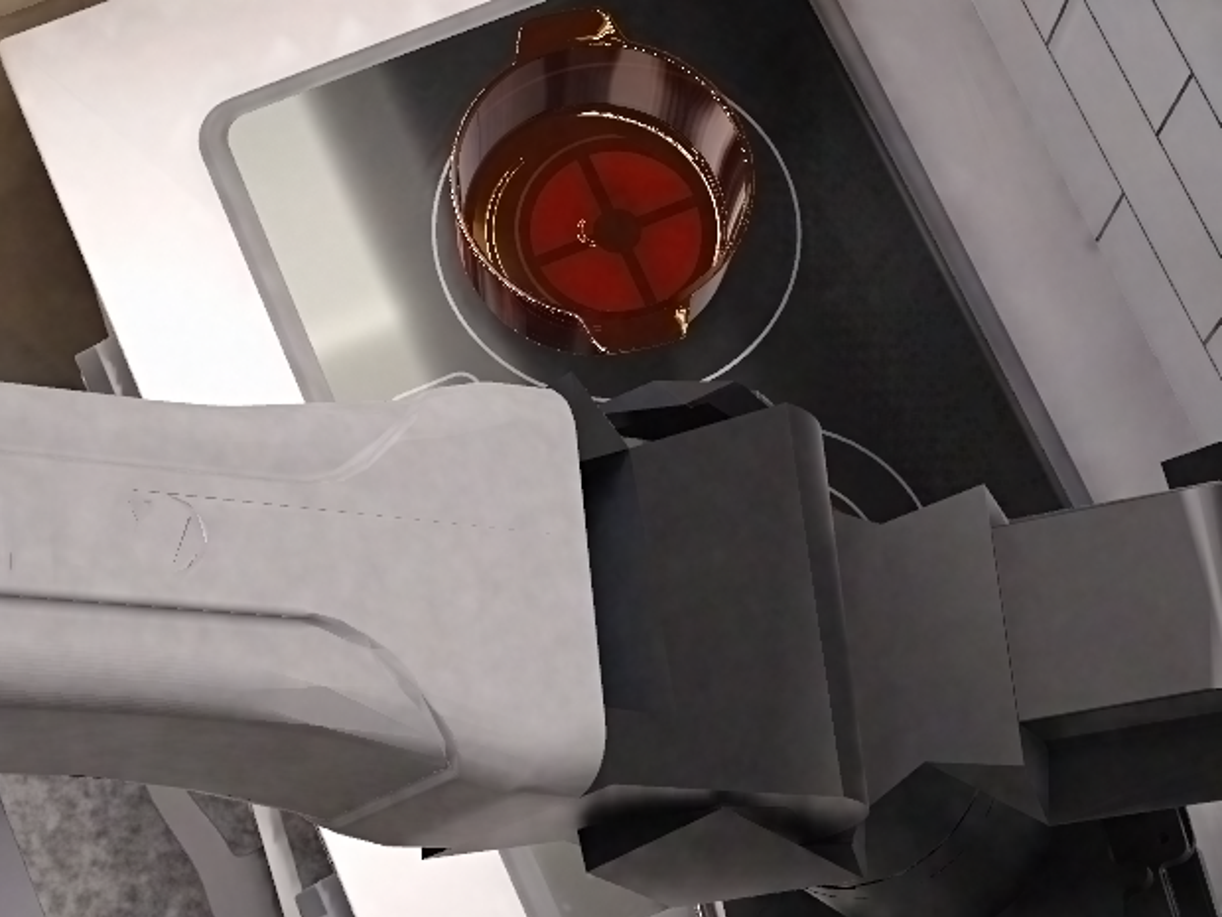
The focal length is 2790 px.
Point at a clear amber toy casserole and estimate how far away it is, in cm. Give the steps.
Location: (572, 146)
Edges: (510, 329), (679, 60)
Size in the image = sqrt((679 - 510)^2 + (329 - 60)^2) = 318 px
Real size: about 9.0 cm
Depth = focal length * real size / size in the image = 2790 * 9.0 / 318 = 79.0 cm
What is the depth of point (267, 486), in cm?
39.9
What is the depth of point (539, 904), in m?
0.759
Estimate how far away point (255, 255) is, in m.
0.811
